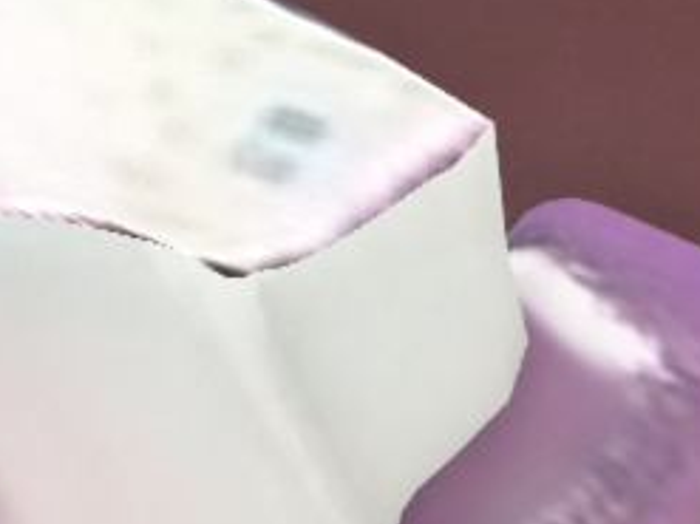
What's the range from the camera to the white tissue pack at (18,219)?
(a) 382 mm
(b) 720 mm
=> (b) 720 mm
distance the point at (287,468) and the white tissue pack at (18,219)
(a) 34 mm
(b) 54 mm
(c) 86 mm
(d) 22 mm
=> (b) 54 mm
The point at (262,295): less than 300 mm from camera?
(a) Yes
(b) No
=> (b) No
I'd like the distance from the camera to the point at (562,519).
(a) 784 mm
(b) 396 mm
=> (a) 784 mm
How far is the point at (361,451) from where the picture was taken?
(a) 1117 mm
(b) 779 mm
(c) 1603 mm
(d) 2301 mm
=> (b) 779 mm
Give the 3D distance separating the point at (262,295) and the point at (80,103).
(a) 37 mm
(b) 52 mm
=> (a) 37 mm
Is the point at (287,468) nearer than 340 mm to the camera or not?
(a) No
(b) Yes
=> (a) No
